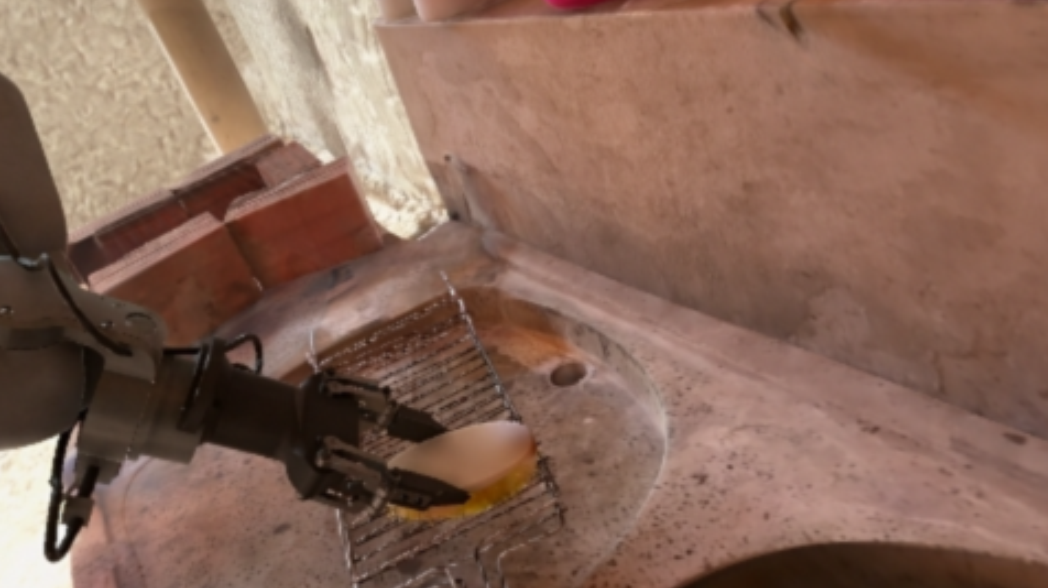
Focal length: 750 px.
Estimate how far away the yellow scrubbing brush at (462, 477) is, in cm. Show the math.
True size ≈ 6.0 cm
Edge pixels: (449, 432), (473, 512)
Apparent size = sqrt((473 - 449)^2 + (512 - 432)^2) = 84 px
Depth = focal length * true size / apparent size = 750 * 6.0 / 84 = 53.6 cm
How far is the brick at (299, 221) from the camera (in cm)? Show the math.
True size ≈ 13.4 cm
Edge pixels: (283, 180), (319, 270)
Apparent size = sqrt((319 - 283)^2 + (270 - 180)^2) = 97 px
Depth = focal length * true size / apparent size = 750 * 13.4 / 97 = 103.6 cm
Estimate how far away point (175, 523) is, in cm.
68.9
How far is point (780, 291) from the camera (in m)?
0.572
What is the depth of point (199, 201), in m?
1.221
